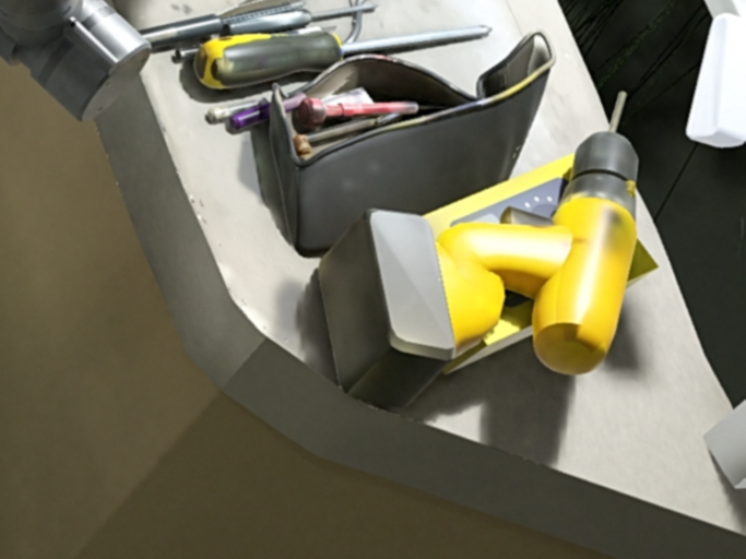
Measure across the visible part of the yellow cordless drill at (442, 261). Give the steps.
Physical size ~ 21.0 cm
Edge pixels: (320, 284), (635, 226)
Apparent size = sqrt((635 - 320)**2 + (284 - 226)**2) = 320 px
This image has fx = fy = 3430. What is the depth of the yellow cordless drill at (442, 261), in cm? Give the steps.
Depth = focal length * physical size / apparent size = 3430 * 21.0 / 320 = 225.1 cm
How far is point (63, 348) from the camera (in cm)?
244.1
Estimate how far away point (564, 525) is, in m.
2.272
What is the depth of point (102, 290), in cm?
239.1
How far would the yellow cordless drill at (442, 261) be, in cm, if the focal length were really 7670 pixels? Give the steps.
Depth = focal length * physical size / apparent size = 7670 * 21.0 / 320 = 503.3 cm
